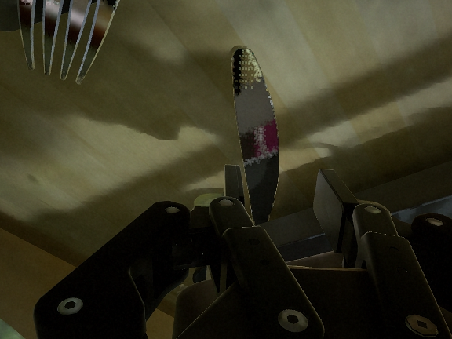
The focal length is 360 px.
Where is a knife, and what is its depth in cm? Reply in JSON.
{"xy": [248, 78], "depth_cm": 17.2}
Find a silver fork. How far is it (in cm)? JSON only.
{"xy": [107, 10], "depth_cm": 10.3}
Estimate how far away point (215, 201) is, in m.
0.125
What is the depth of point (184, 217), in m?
0.116
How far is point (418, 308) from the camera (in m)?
0.076
